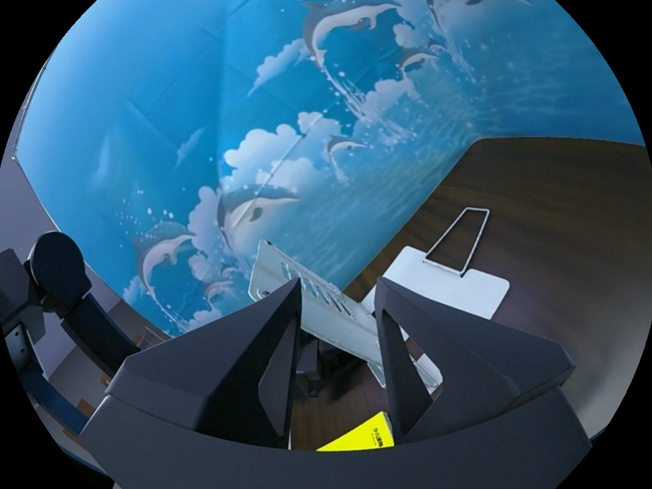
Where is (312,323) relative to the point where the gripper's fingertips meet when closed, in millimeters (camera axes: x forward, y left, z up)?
(43, 14, -30)

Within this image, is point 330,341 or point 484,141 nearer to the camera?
point 330,341

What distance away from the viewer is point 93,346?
223mm

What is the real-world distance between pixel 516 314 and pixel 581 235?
0.347 feet

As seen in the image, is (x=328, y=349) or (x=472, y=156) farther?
(x=472, y=156)

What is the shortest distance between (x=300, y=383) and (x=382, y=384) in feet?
0.353

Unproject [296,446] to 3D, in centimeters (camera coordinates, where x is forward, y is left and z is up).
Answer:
(23.8, 4.2, -28.8)

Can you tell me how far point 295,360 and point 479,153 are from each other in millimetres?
454

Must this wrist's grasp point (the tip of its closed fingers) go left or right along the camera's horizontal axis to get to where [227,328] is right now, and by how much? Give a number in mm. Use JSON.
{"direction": "left", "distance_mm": 25}

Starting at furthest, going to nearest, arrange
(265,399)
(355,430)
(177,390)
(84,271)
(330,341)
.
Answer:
(84,271) > (355,430) > (330,341) > (265,399) > (177,390)

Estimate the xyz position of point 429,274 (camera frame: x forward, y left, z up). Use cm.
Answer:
(28.5, -13.8, -3.9)

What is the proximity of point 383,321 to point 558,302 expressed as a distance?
0.180m

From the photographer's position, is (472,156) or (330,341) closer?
(330,341)

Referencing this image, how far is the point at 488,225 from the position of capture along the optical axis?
24.5 centimetres

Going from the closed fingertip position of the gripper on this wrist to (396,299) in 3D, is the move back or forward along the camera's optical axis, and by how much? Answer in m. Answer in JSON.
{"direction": "back", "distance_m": 0.029}

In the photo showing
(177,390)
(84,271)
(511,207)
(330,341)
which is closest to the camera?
(177,390)

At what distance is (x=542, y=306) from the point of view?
0.133 meters

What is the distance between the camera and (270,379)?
0.223 ft

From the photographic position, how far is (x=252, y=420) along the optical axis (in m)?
0.032

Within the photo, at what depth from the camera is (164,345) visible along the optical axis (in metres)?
0.031

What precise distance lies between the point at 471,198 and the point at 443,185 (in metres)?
0.095

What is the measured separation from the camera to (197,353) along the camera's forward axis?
1.20 inches

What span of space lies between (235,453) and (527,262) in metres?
0.263

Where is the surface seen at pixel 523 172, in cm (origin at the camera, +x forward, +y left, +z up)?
(22.9, -27.6, 10.0)

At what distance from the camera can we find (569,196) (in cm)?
14.8

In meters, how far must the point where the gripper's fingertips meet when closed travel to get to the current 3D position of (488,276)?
0.200

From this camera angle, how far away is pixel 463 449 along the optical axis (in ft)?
0.048
